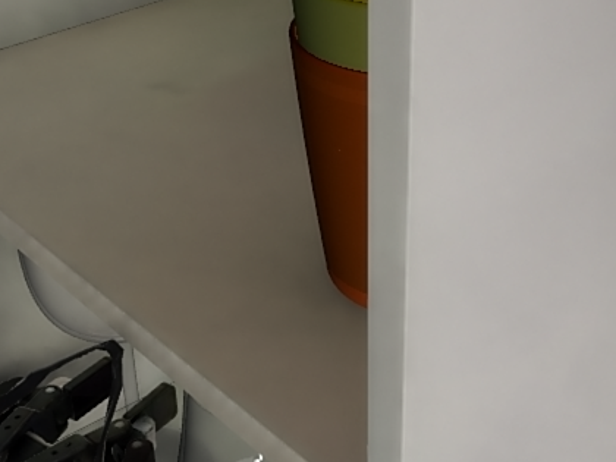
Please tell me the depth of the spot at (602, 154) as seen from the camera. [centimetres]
26.1
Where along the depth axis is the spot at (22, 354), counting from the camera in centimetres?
63.0
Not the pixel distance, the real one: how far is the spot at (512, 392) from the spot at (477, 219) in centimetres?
5.8
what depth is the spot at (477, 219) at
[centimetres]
24.0
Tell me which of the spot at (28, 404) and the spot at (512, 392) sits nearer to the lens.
spot at (512, 392)
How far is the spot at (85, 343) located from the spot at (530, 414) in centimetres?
41.5
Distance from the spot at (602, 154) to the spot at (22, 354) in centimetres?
44.2
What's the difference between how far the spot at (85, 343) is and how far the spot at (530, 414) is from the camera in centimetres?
37.1
